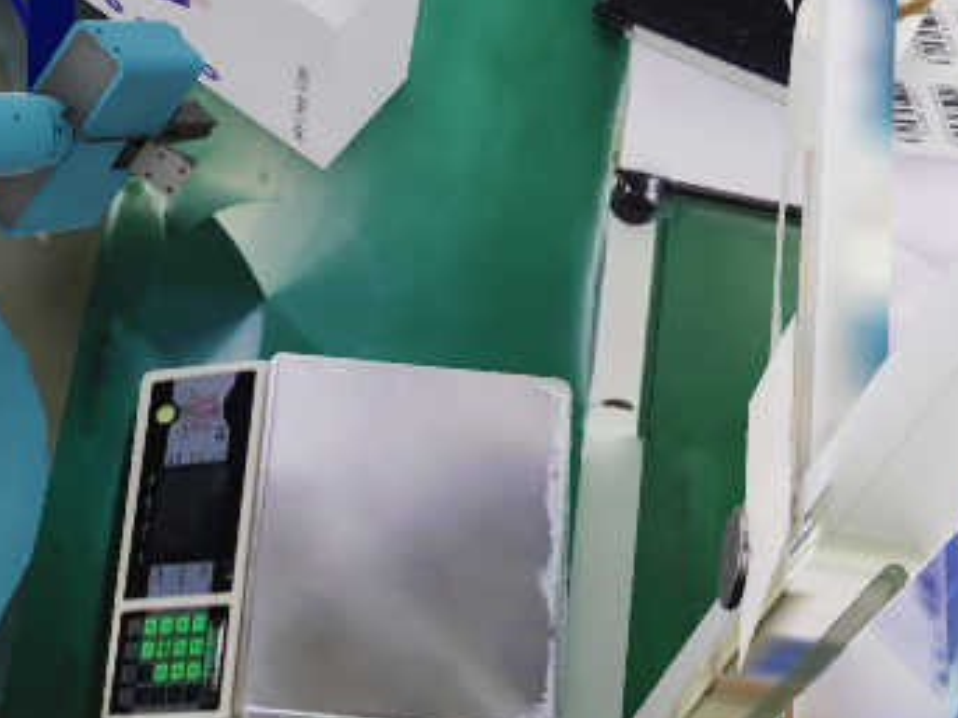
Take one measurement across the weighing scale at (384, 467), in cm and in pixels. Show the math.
Physical span ~ 21.4 cm
Opposite edges: (254, 536), (566, 565)
Span in the image = sqrt((566 - 254)**2 + (565 - 536)**2) = 313 px
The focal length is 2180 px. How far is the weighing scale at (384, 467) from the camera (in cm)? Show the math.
Depth = focal length * physical span / span in the image = 2180 * 21.4 / 313 = 149.0 cm
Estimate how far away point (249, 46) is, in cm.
167.9
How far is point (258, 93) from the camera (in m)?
1.732
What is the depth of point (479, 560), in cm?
149.1
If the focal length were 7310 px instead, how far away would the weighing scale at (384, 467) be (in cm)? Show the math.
Depth = focal length * physical span / span in the image = 7310 * 21.4 / 313 = 499.8 cm
